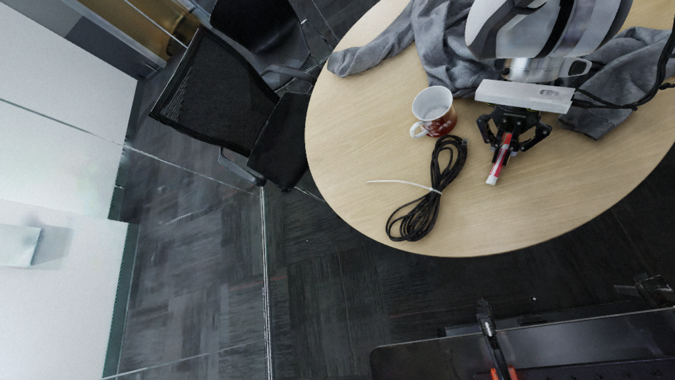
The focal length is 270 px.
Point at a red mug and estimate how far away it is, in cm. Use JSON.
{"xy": [430, 107], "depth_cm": 70.9}
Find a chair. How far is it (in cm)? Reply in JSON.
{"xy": [225, 108], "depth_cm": 132.7}
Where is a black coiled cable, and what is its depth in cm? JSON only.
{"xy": [435, 188], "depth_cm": 62.1}
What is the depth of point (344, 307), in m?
1.46
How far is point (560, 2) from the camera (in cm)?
32.2
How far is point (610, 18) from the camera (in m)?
0.32
